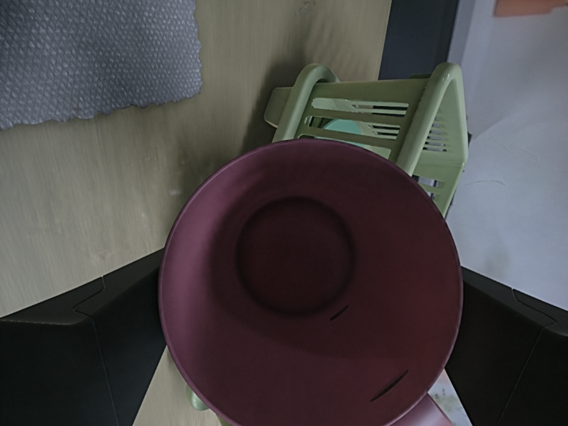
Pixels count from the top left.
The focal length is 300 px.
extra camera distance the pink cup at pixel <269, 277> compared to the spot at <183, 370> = 88 mm
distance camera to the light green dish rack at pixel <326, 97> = 302 mm
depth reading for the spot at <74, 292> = 64 mm
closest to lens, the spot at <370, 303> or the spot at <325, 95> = The spot at <370, 303>
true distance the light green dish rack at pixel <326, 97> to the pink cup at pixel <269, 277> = 211 mm
